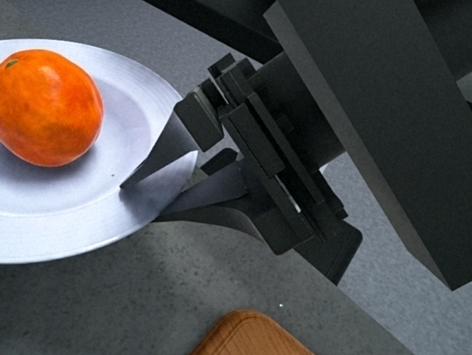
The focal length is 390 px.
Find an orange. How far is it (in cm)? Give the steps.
Pixel: (27, 94)
Opposite edges: (4, 145), (81, 68)
Apparent span = √((81 - 4)² + (145 - 68)²) = 109 px
Physical span ≈ 7.1 cm
Distance from the camera = focal length × physical span / apparent span = 390 × 7.1 / 109 = 25.4 cm
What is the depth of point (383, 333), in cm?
34.1
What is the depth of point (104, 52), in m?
0.349
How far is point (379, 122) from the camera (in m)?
0.095
